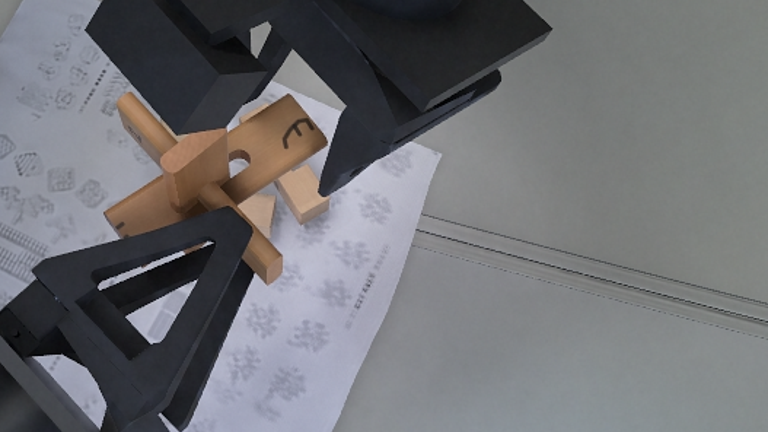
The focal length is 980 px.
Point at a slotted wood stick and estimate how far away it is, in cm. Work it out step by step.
Position in the image: (191, 162)
Edge pixels: (166, 189), (227, 143)
Size in the image = √((227 - 166)² + (189 - 143)²) = 76 px
Physical size ≈ 2.9 cm
Distance = focal length · physical size / size in the image = 980 · 2.9 / 76 = 37.4 cm
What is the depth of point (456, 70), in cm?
30.1
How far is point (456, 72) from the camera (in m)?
0.301
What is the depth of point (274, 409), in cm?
54.1
